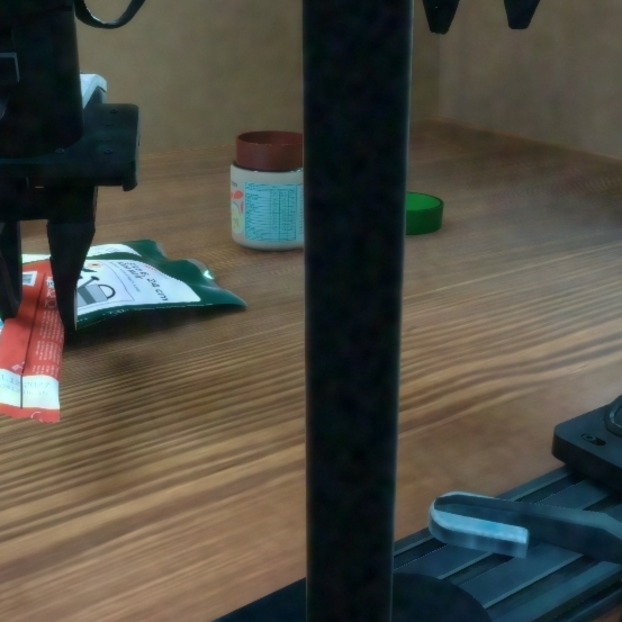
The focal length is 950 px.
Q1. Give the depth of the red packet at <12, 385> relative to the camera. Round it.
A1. 40 centimeters

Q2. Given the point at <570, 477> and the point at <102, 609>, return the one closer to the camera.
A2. The point at <102, 609>

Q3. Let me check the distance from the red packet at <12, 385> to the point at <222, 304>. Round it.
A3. 24 centimeters

